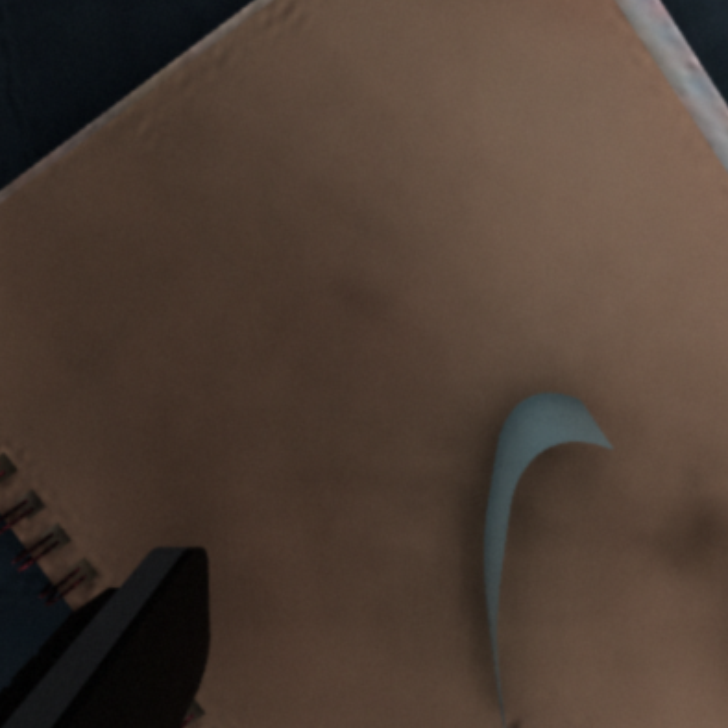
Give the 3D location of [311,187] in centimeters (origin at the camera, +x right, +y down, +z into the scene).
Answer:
(-0.9, -3.3, 8.9)

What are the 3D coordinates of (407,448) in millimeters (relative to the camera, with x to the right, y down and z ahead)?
(9, 13, 102)

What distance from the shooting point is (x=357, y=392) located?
0.10 m

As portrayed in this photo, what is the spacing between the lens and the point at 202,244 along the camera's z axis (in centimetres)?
9.6

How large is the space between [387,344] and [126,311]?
0.05m

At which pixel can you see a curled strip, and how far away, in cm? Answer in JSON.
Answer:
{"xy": [540, 412], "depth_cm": 8.7}

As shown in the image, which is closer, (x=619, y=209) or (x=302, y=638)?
(x=619, y=209)

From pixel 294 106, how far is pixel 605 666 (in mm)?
120

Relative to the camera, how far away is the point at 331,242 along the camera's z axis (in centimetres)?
9.2

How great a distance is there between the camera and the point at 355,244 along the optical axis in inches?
3.59

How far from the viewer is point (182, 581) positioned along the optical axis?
0.09 m

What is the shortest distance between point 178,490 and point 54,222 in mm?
55

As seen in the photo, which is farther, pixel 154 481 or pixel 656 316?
pixel 154 481

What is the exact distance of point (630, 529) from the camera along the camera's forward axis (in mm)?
100

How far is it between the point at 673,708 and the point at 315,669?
6.9 cm

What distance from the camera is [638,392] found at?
0.301ft

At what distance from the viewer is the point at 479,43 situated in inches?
3.00
